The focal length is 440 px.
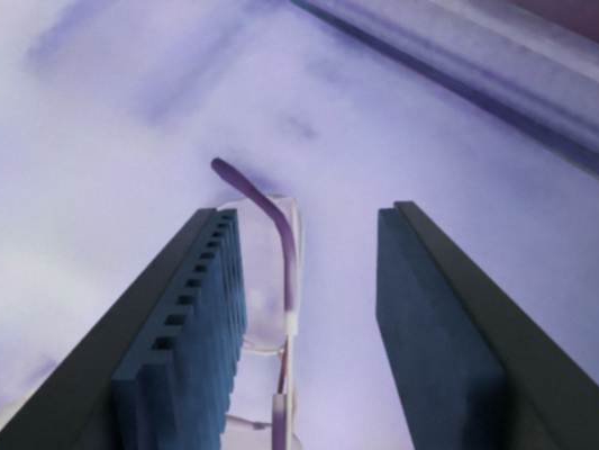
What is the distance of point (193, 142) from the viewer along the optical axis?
0.552ft

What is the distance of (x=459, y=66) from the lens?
6.64 inches

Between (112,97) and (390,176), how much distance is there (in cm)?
11.6

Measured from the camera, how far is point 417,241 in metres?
0.063

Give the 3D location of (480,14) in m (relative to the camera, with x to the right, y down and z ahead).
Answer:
(0.062, -0.072, 0.150)

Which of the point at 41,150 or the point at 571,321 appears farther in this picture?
the point at 41,150

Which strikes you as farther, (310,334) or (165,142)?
(165,142)

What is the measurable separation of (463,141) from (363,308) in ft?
0.244

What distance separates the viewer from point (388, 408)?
13.4 centimetres

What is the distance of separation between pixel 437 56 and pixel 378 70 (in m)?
0.023

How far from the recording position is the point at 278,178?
0.162m

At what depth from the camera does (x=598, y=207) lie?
0.507 feet

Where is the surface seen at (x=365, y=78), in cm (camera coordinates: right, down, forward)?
(2.7, -5.9, 17.6)

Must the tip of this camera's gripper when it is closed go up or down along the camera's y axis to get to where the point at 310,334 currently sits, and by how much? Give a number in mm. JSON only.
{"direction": "down", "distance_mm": 28}

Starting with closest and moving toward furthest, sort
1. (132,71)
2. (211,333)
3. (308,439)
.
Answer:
(211,333), (308,439), (132,71)

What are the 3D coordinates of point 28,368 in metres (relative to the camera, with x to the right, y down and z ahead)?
(-0.088, 0.047, 0.141)

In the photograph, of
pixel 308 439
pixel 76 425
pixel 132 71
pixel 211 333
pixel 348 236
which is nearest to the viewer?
pixel 76 425

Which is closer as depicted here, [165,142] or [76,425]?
[76,425]

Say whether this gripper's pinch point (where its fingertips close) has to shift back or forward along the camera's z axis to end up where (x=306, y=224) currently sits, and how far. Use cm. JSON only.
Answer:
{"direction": "forward", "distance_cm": 7.3}

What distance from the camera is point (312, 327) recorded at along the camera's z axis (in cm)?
14.3

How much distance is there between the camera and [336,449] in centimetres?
13.1

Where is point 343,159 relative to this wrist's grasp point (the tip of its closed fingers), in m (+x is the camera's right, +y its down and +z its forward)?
(0.015, -0.032, 0.081)

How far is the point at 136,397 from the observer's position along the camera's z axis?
0.036m

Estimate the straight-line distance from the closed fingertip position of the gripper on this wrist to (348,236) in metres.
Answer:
0.073

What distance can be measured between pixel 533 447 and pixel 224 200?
0.451ft

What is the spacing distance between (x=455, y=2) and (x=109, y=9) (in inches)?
5.73

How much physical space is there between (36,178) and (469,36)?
168mm
